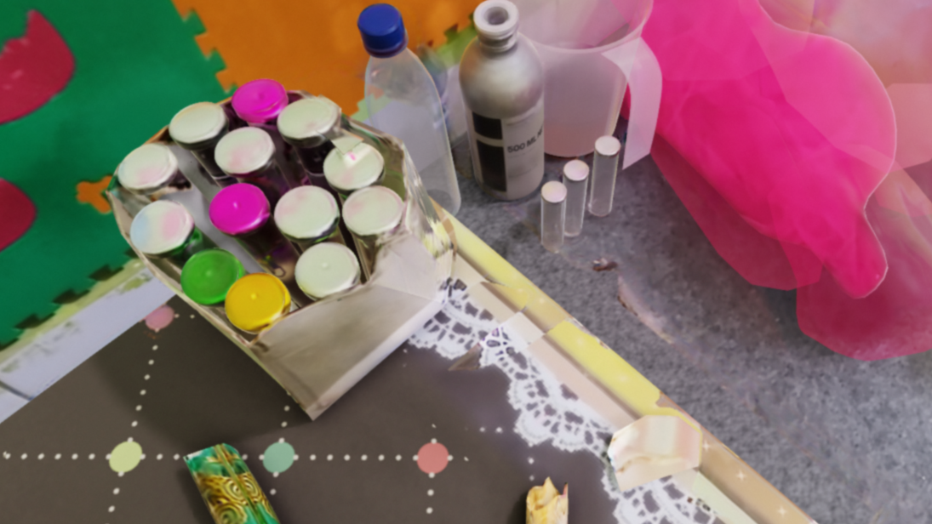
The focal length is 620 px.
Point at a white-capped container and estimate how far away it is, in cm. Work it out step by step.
Location: (155, 239)
Endpoints: (149, 256), (193, 217)
Size in the image = sqrt((193 - 149)^2 + (256 - 217)^2) = 59 px
Physical size ≈ 2.0 cm
Distance from the camera = focal length * physical size / size in the image = 620 * 2.0 / 59 = 21.0 cm
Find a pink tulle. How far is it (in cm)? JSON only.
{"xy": [809, 178], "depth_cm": 49.4}
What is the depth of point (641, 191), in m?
0.640
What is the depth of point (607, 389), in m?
0.288
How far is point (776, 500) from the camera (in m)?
0.266
